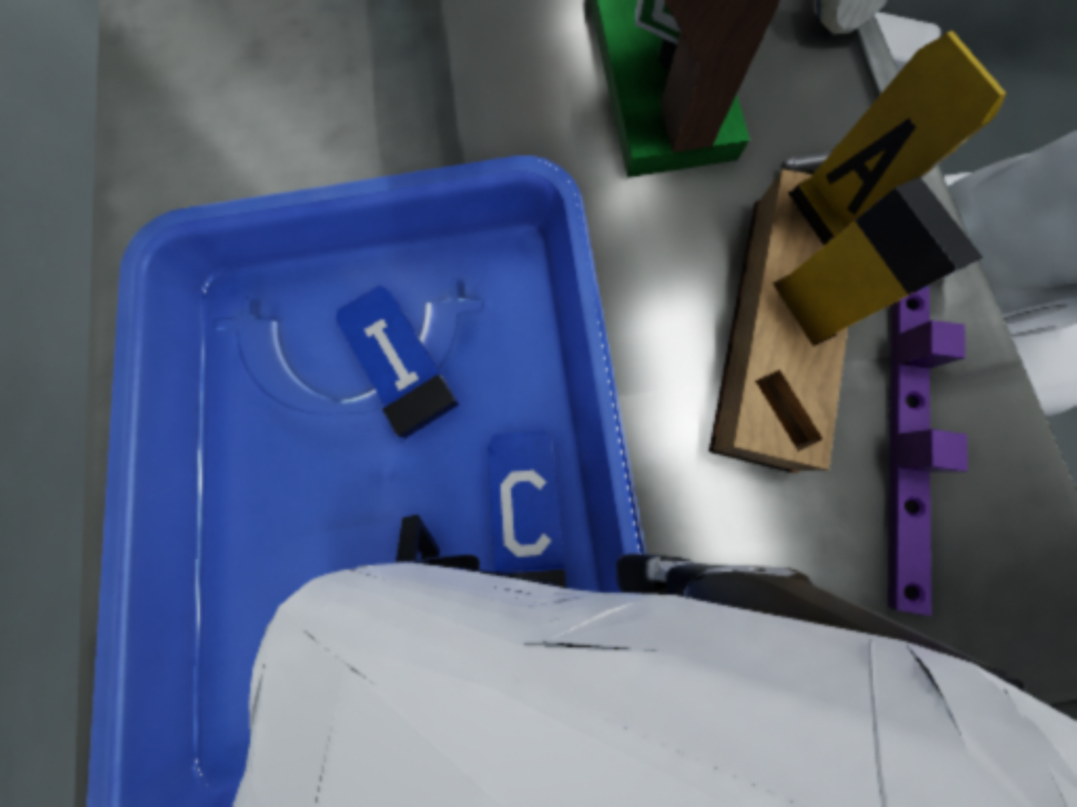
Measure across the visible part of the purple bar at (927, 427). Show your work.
Actual size: about 14.6 cm
Endpoints: (926, 615), (929, 319)
Apparent size = sqrt((929 - 926)^2 + (615 - 319)^2) = 296 px
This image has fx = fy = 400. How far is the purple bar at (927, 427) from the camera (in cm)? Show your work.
Distance from the camera = focal length * actual size / apparent size = 400 * 14.6 / 296 = 19.7 cm
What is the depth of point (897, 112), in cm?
15.9
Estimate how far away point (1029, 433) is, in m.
0.22
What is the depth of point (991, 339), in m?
0.23
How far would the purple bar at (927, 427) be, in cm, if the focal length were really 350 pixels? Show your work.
Distance from the camera = focal length * actual size / apparent size = 350 * 14.6 / 296 = 17.3 cm
